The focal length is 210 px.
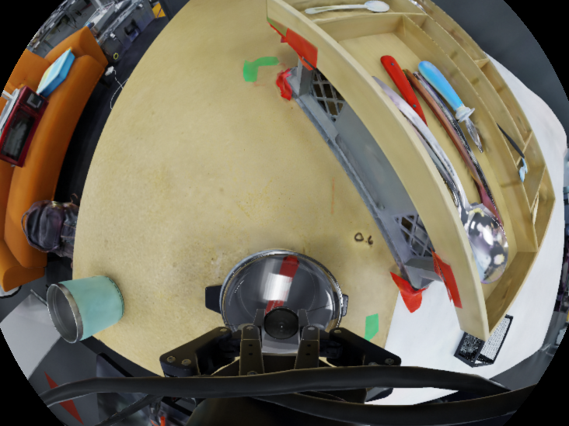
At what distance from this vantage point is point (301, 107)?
293 millimetres

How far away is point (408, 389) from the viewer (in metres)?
0.252

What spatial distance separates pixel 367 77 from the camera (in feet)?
0.439

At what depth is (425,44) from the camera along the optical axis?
0.157 metres

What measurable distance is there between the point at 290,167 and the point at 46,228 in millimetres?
1453

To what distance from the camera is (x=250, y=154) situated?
28.7 cm

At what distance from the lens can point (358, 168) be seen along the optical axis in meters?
0.269

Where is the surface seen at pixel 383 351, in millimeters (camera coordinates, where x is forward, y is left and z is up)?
(95, -58, -81)

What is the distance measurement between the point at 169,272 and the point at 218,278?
7.6 centimetres

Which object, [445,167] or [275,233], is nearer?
[445,167]

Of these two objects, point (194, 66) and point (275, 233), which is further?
point (194, 66)

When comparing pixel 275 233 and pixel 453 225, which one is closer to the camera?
pixel 453 225

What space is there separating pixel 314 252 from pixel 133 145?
344mm

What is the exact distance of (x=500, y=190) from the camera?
0.547ft

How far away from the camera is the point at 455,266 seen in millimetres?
142

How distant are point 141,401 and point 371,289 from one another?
0.292 meters

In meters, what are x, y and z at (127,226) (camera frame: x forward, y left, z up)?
(0.272, 0.250, -0.021)
